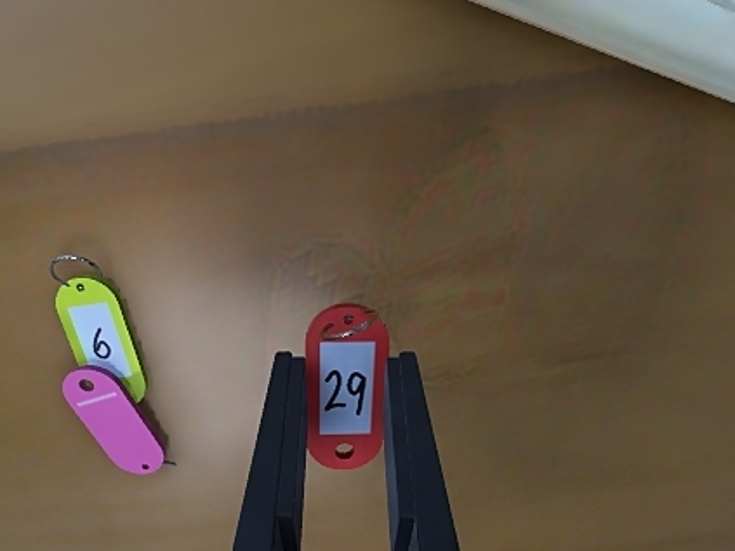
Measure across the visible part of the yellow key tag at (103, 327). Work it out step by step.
Real size ≈ 2.3 cm
Edges: (67, 340), (128, 319)
Size in pixels = √((128 − 67)² + (340 − 319)²) = 65 px
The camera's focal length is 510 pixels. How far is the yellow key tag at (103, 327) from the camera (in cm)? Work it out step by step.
Depth = focal length × real size ÷ size in pixels = 510 × 2.3 ÷ 65 = 18.0 cm
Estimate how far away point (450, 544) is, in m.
0.090
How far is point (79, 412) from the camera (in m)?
0.181
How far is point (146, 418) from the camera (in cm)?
18.5
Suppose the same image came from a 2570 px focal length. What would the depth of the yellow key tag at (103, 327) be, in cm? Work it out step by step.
Depth = focal length × real size ÷ size in pixels = 2570 × 2.3 ÷ 65 = 90.9 cm
